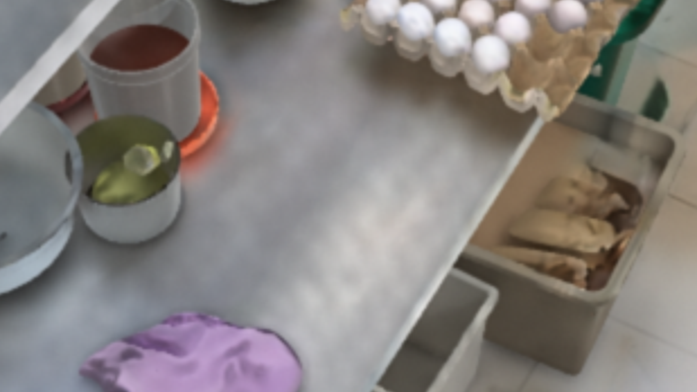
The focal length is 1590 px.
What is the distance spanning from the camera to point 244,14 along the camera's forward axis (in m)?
1.982

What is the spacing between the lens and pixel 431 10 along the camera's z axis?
187.8 cm

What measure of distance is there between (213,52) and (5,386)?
50.8 cm

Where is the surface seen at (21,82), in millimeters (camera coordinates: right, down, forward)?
(-271, -94, 1305)

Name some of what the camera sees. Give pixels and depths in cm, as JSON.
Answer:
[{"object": "purple cloth", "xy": [208, 375], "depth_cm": 164.9}, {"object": "brown egg tray", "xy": [546, 55], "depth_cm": 188.1}]

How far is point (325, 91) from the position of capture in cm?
190.7

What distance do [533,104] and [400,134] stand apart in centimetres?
16.1

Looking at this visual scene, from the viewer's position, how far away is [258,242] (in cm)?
177.7

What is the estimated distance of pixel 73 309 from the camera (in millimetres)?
1725

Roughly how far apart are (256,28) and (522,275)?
683 millimetres

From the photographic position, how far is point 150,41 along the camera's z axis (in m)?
1.838

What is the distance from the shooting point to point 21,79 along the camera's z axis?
130.5cm

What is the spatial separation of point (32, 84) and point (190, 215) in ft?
1.633

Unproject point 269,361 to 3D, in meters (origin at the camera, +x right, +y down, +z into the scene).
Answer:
(-0.083, 0.174, 1.670)

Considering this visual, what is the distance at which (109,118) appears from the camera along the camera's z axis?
1776 millimetres
